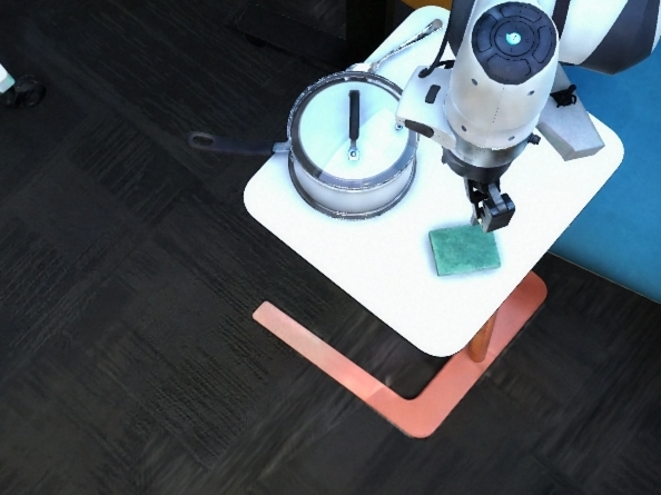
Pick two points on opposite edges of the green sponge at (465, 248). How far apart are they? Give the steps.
Actual size ~ 8.1 cm
Edge pixels: (433, 254), (496, 244)
Size in pixels = sqrt((496 - 433)**2 + (254 - 244)**2) = 64 px
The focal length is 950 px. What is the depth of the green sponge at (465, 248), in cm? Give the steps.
Depth = focal length * actual size / size in pixels = 950 * 8.1 / 64 = 120.2 cm
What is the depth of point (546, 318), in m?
1.807
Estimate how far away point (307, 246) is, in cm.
126.0
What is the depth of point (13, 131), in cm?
208.0
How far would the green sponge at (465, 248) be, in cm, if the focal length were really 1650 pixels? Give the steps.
Depth = focal length * actual size / size in pixels = 1650 * 8.1 / 64 = 208.8 cm
